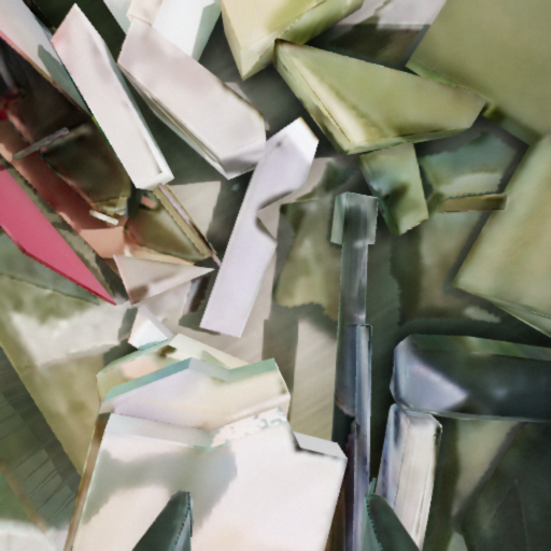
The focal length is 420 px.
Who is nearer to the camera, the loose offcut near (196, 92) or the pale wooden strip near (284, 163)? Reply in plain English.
The closer one is the loose offcut.
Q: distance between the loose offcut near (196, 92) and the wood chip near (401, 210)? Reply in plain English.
~3.8in
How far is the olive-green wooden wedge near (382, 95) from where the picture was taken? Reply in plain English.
Roughly 6.6in.
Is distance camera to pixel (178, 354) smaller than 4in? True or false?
False
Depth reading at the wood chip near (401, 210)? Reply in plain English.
7.0in from the camera.
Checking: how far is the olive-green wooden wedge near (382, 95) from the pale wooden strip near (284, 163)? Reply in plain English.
I get 1.9in.
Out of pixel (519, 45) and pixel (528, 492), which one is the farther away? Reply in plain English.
Pixel (528, 492) is the farther one.
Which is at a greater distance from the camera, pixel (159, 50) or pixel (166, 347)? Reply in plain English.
The more distant is pixel (166, 347).
